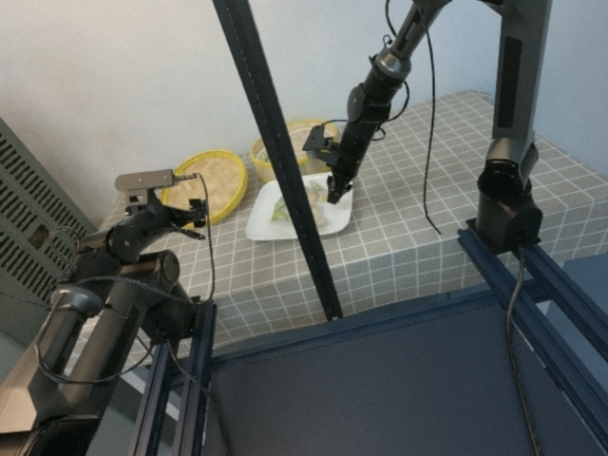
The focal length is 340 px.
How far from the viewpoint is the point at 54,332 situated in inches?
14.39

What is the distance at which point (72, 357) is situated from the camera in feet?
2.507

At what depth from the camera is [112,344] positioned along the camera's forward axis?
43.1 centimetres

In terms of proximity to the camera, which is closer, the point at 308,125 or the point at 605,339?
the point at 605,339

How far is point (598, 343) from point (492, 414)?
0.594 feet

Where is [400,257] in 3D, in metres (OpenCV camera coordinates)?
(0.195, 0.061, 0.681)

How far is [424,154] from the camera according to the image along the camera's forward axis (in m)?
0.899

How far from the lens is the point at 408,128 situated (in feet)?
3.358

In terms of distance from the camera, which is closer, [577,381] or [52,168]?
[577,381]

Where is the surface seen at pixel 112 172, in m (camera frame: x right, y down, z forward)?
(-0.672, -0.195, 1.180)

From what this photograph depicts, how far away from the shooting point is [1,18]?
0.879 metres

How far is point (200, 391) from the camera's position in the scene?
1.760ft

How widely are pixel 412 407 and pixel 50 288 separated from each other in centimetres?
48.6

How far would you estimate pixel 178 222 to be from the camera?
0.611m

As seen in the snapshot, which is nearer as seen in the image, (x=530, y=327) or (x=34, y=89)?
(x=530, y=327)

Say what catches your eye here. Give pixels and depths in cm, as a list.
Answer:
- cart wires (177, 362): 55.0 cm

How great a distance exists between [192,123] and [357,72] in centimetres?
55.7

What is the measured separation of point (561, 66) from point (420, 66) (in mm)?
492
